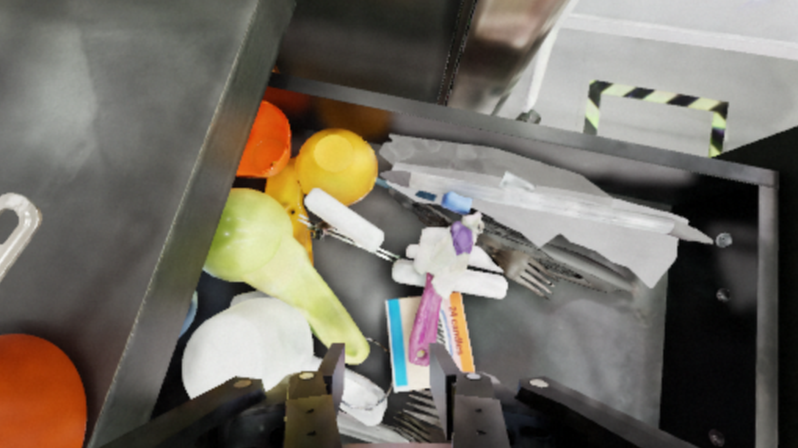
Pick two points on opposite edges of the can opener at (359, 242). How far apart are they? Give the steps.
True size ~ 12.1 cm
Edges: (305, 206), (424, 285)
Apparent size = sqrt((424 - 305)**2 + (285 - 206)**2) = 143 px
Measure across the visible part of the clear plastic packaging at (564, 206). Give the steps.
True size ~ 25.5 cm
Edges: (381, 172), (703, 233)
Apparent size = sqrt((703 - 381)**2 + (233 - 172)**2) = 328 px
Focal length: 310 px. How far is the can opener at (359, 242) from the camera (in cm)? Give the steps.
Distance = focal length * true size / apparent size = 310 * 12.1 / 143 = 26.2 cm
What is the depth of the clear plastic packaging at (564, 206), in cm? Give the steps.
Distance = focal length * true size / apparent size = 310 * 25.5 / 328 = 24.1 cm
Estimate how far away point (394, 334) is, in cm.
25.7
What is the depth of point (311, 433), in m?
0.064
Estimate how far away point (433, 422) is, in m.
0.253
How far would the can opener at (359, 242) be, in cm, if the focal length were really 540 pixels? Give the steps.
Distance = focal length * true size / apparent size = 540 * 12.1 / 143 = 45.7 cm
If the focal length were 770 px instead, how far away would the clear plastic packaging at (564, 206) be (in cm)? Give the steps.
Distance = focal length * true size / apparent size = 770 * 25.5 / 328 = 59.9 cm
